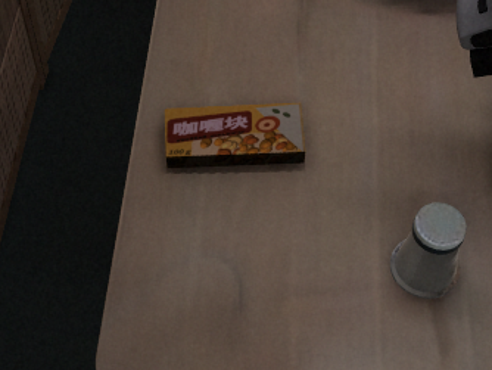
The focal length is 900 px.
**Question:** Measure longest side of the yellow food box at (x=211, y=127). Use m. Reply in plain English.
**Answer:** 0.152 m end to end.

